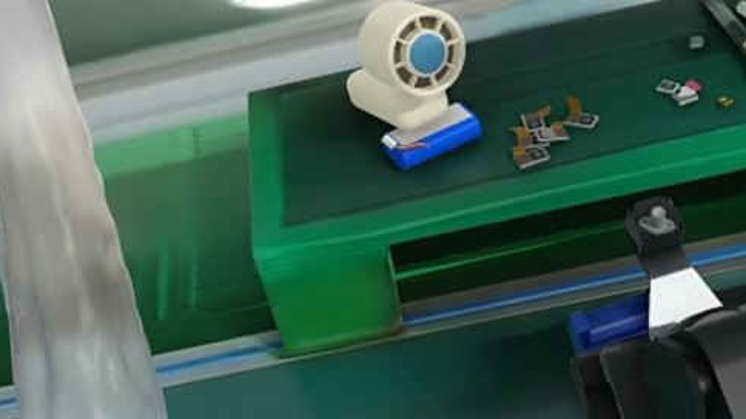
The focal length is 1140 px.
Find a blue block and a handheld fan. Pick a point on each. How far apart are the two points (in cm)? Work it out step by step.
Blue block: at (458, 116), depth ≈ 87.5 cm
Handheld fan: at (406, 56), depth ≈ 80.1 cm
Difference across the image ≈ 5.1 cm
Depth difference = 87.5 − 80.1 = 7.4 cm
Distance = √(difference across the image² + depth difference²) = √(5.1² + 7.4²) = 9.0 cm
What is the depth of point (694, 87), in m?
0.867
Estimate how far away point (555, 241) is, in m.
0.946
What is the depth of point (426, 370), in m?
0.867
